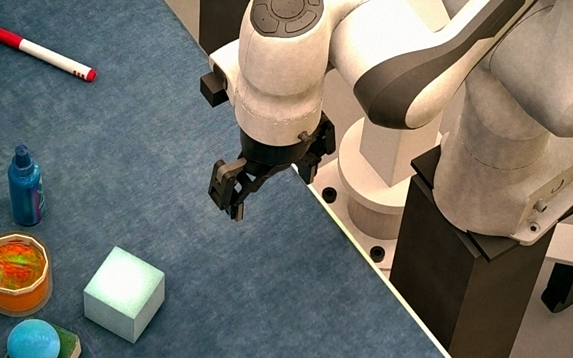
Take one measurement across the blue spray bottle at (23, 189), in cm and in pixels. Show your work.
True size ≈ 4.0 cm
Endpoints: (9, 191), (42, 187)
Apparent size = √((42 − 9)² + (191 − 187)²) = 33 px
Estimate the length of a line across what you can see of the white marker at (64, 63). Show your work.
True size ≈ 11.1 cm
Endpoints: (20, 43), (95, 77)
Apparent size = √((95 − 20)² + (77 − 43)²) = 82 px
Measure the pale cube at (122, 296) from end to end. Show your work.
True size ≈ 9.7 cm
Endpoints: (104, 327), (144, 261)
Apparent size = √((144 − 104)² + (327 − 261)²) = 77 px
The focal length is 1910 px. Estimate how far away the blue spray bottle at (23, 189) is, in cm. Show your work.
Depth = focal length × true size / apparent size = 1910 × 4.0 / 33 = 231.5 cm
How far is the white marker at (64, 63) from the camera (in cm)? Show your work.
Depth = focal length × true size / apparent size = 1910 × 11.1 / 82 = 258.5 cm
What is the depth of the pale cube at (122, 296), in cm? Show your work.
Depth = focal length × true size / apparent size = 1910 × 9.7 / 77 = 240.6 cm
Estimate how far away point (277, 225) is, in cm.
239.7
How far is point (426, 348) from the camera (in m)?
2.321
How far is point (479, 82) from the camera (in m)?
2.202
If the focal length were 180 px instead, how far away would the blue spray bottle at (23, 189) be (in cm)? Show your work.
Depth = focal length × true size / apparent size = 180 × 4.0 / 33 = 21.8 cm
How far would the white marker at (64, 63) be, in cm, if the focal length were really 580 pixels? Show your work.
Depth = focal length × true size / apparent size = 580 × 11.1 / 82 = 78.5 cm
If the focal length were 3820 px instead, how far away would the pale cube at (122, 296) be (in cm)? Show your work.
Depth = focal length × true size / apparent size = 3820 × 9.7 / 77 = 481.2 cm
